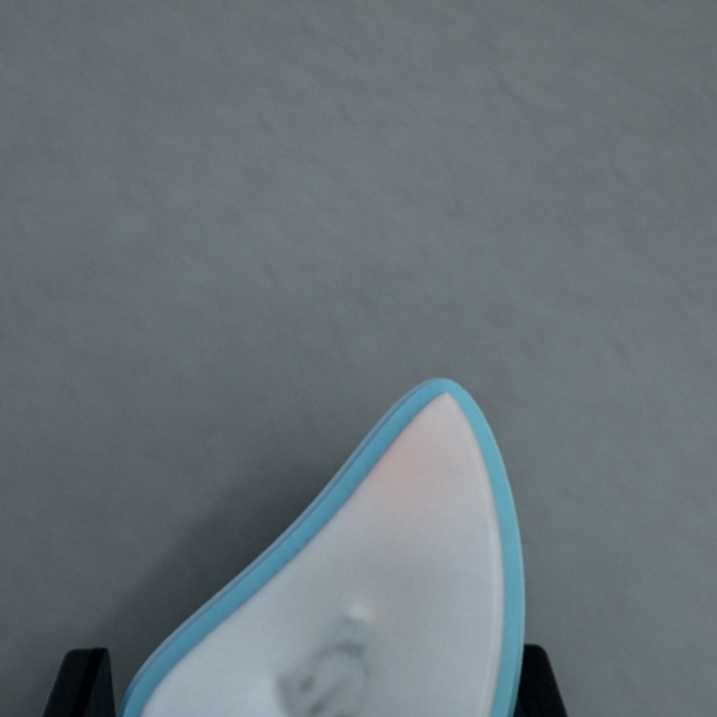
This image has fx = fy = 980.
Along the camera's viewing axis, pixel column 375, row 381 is 0.222 metres out.
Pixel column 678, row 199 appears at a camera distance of 0.238 metres.
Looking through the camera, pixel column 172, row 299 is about 0.226 metres away.
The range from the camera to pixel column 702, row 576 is 0.211 metres.
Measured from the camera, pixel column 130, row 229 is 0.232 metres away.
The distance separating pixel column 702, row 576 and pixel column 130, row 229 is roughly 0.149 metres.
